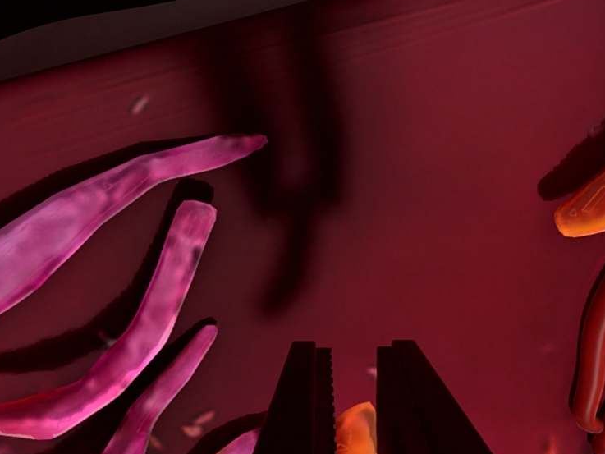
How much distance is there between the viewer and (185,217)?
166mm

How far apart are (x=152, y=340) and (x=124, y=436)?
0.029 metres

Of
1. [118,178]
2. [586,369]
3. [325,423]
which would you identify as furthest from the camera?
[586,369]

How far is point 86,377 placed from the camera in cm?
17.1

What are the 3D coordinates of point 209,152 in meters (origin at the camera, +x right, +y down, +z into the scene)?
(-0.023, -0.019, 0.168)

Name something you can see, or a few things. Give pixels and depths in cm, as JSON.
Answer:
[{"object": "curved pink strip", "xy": [194, 234], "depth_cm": 16.8}]

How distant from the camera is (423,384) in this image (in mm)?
109

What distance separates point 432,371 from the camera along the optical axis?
115 mm

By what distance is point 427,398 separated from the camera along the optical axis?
103 millimetres

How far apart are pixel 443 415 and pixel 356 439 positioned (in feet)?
0.128

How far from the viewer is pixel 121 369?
170mm

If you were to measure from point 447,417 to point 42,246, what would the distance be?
0.108 meters

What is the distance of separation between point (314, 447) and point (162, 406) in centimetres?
10.2

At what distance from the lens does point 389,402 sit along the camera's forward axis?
108 millimetres

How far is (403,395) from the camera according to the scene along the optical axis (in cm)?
10.7

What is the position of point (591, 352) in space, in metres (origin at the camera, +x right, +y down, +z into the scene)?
(0.089, 0.039, 0.208)

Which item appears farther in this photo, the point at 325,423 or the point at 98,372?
the point at 98,372
